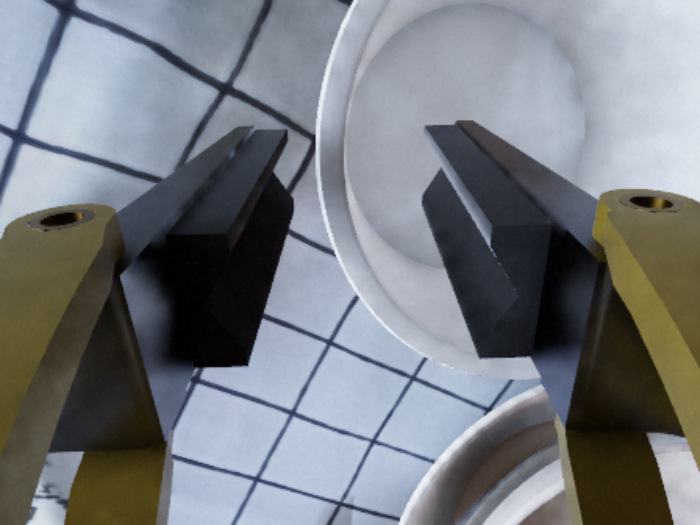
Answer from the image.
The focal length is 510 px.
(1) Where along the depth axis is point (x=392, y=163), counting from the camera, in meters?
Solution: 0.212
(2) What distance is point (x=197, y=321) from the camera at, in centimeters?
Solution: 6.9
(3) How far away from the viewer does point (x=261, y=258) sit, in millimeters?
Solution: 93
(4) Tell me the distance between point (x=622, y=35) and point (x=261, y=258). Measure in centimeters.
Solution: 16.7
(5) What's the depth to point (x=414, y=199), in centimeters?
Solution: 21.8
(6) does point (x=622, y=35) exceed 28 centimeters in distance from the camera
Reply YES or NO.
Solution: NO
